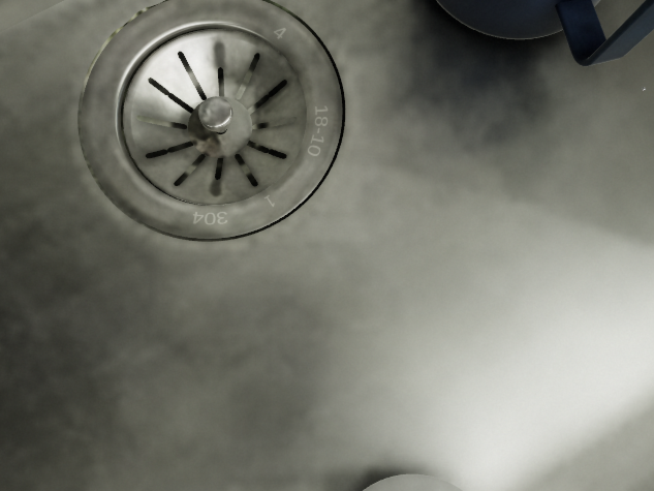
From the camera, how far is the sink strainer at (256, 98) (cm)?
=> ~25.4 centimetres.
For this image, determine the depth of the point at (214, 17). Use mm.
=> ~246 millimetres.
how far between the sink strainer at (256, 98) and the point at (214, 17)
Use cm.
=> ~4.0 centimetres.
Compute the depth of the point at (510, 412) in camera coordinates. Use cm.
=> ~21.5 centimetres.
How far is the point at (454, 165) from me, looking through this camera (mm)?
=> ~234 millimetres.
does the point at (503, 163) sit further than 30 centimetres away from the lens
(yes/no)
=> No.
